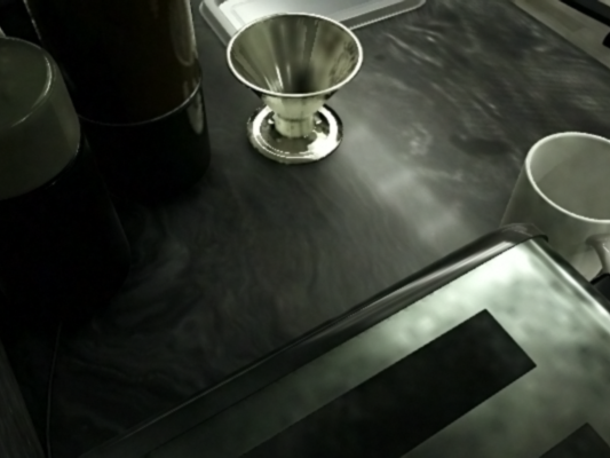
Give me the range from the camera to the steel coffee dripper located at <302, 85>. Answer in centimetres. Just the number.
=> 52.4
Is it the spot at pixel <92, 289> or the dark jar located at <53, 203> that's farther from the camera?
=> spot at pixel <92, 289>
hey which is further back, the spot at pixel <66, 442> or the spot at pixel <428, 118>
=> spot at pixel <428, 118>
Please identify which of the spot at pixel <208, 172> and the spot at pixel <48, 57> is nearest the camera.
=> spot at pixel <48, 57>
